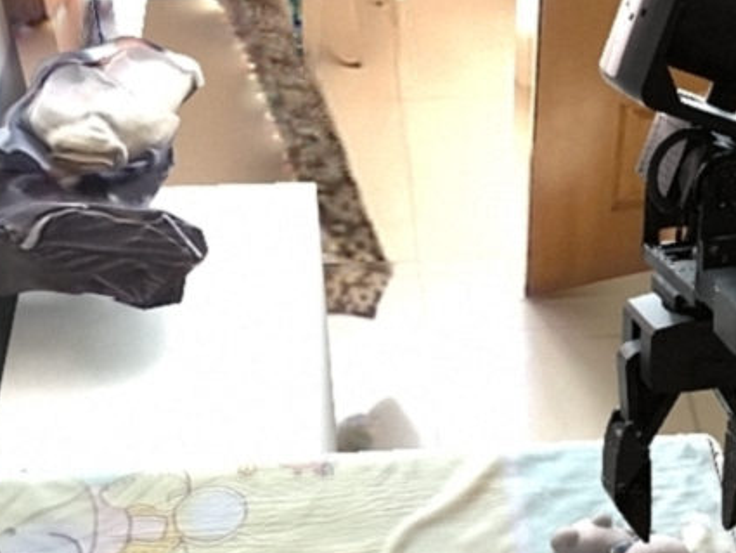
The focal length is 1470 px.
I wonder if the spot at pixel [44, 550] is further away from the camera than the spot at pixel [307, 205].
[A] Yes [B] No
[B] No
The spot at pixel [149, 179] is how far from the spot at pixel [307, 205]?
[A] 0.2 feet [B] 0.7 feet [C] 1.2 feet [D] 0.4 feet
[B] 0.7 feet
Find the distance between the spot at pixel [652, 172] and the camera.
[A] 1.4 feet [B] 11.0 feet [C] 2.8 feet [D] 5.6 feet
[C] 2.8 feet
